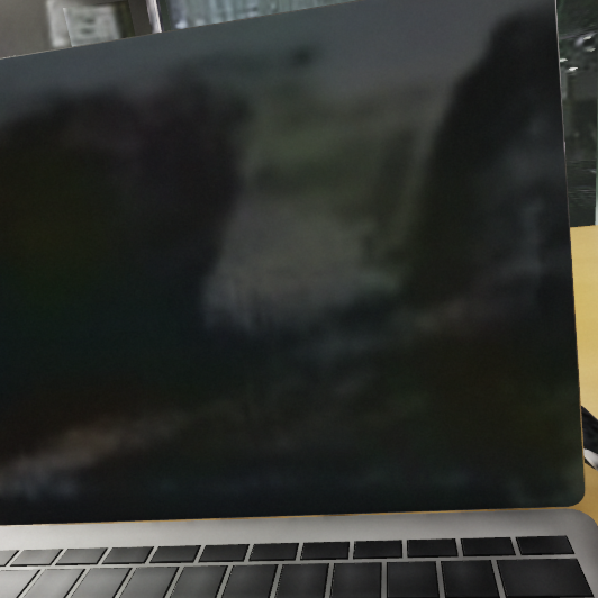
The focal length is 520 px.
- farther from lens, the spot at [52, 427] or the spot at [322, 179]: The spot at [52, 427]
- real distance the open laptop @ [289, 165] to the spot at [82, 443]: 16 centimeters
- deeper object, the open laptop @ [289, 165] vs the spot at [82, 443]: The spot at [82, 443]
- farther object (the spot at [27, 519] | the spot at [490, 337]): The spot at [27, 519]
- the spot at [98, 438] distance from lens: 25 centimeters
